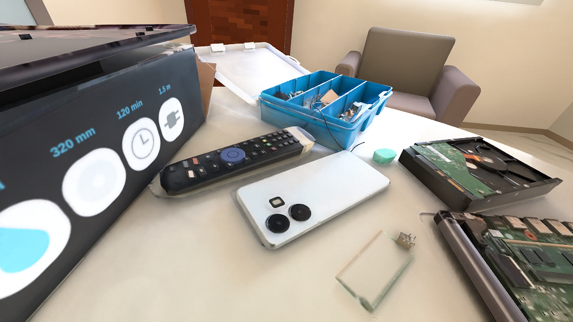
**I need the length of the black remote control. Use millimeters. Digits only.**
182

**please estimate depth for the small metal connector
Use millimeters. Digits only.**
185

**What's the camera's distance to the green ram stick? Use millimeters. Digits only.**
176

